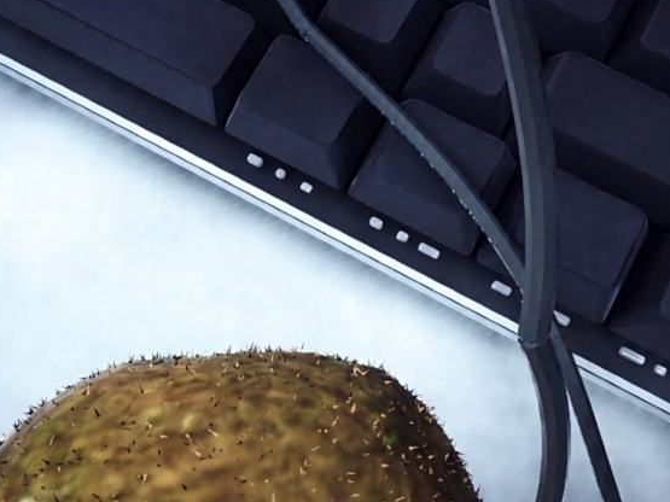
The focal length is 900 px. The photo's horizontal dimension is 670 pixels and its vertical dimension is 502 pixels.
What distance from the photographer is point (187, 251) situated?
172 millimetres

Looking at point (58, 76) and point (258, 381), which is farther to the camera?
point (58, 76)

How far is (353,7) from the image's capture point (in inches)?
5.63

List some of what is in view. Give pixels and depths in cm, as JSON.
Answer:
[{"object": "thin dark grey cable", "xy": [508, 5], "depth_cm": 6.4}]

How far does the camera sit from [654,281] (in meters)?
0.136

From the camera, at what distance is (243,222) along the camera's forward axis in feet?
0.570

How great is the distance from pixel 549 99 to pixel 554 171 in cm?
7.2

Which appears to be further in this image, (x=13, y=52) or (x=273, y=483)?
(x=13, y=52)

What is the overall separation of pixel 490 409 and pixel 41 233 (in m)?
0.091

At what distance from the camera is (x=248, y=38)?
143mm

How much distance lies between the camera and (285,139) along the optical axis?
0.465 ft

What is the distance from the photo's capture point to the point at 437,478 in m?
0.079

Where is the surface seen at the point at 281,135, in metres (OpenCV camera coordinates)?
(-0.008, -0.018, 0.141)

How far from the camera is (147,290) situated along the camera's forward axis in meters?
0.170

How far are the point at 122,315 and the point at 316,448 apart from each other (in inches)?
4.06

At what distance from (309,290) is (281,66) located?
4.7 centimetres

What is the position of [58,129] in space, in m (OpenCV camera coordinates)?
(-0.055, -0.024, 0.177)

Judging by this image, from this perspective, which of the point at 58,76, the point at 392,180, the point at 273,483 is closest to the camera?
the point at 273,483
